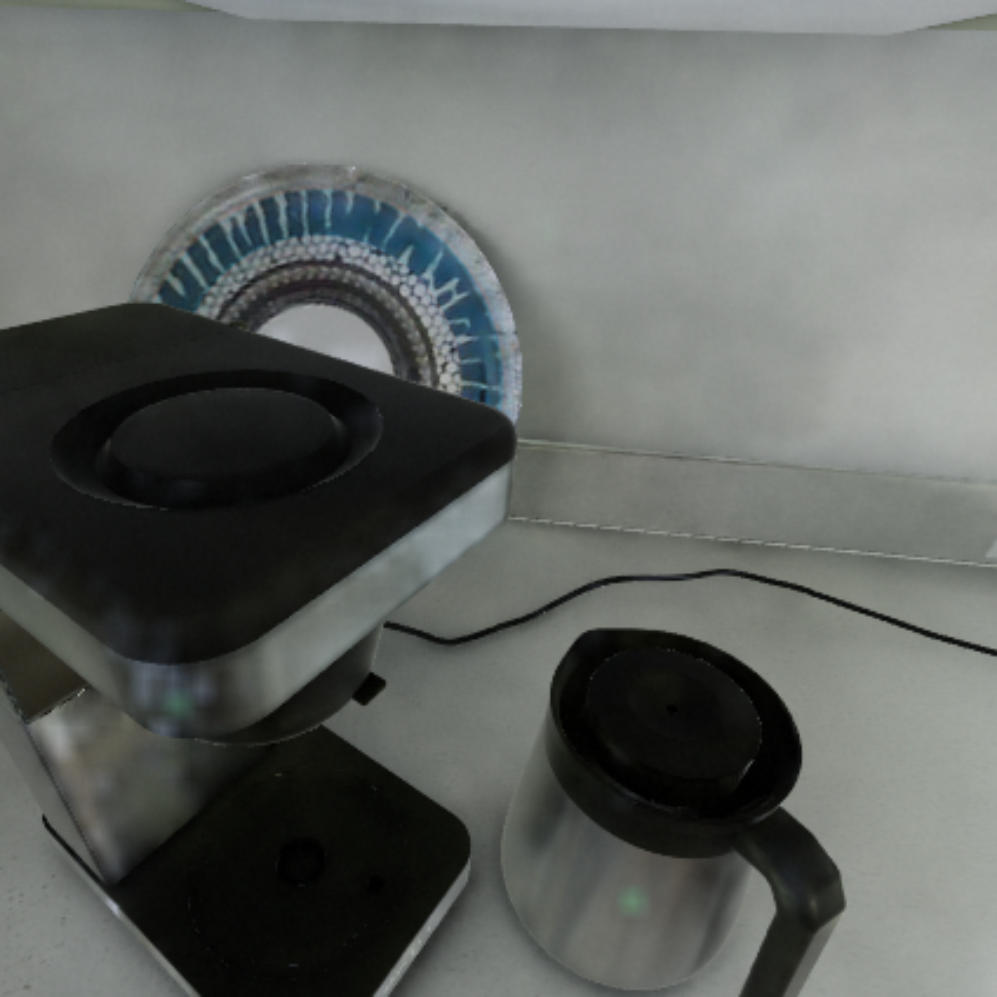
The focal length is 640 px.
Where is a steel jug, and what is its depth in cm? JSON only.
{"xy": [603, 847], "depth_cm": 33.5}
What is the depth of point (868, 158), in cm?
57.6
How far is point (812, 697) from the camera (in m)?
0.593
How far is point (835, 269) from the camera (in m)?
0.629
